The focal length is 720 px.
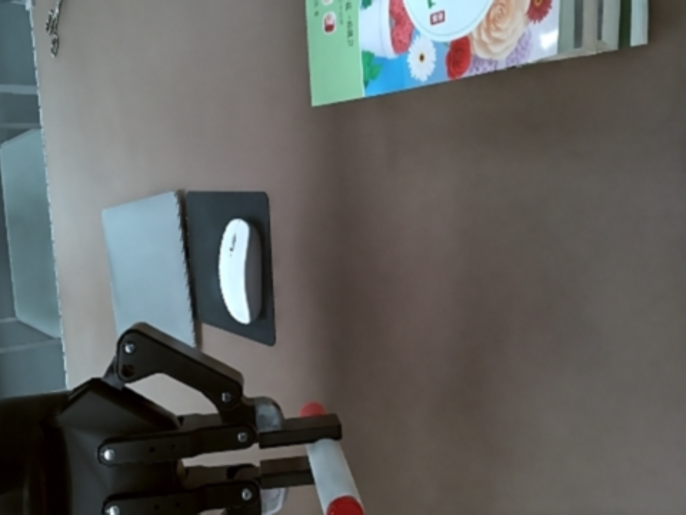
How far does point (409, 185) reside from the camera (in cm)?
55.9

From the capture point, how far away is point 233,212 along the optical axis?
0.799 meters

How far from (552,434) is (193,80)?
1.945 ft

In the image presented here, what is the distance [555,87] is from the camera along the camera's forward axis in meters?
0.440

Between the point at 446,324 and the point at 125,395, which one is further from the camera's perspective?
the point at 446,324

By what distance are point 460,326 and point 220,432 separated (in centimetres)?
25.5

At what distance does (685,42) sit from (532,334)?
199mm

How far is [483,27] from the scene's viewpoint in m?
0.414

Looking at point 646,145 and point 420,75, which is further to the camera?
point 420,75

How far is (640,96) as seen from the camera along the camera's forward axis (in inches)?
15.57

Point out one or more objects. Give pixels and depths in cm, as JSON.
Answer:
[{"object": "book", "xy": [628, 22], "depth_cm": 38.4}, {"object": "white computer mouse", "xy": [246, 302], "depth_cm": 75.0}]

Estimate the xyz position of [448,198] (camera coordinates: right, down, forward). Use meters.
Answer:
(0.077, -0.043, 0.526)

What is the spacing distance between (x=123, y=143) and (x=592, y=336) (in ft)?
2.697

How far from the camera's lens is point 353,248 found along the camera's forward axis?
0.626 metres

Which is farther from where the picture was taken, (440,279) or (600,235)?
(440,279)

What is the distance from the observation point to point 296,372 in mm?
727

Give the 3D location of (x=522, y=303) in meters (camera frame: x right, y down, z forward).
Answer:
(0.120, 0.031, 0.479)

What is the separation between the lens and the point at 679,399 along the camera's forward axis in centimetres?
39.5
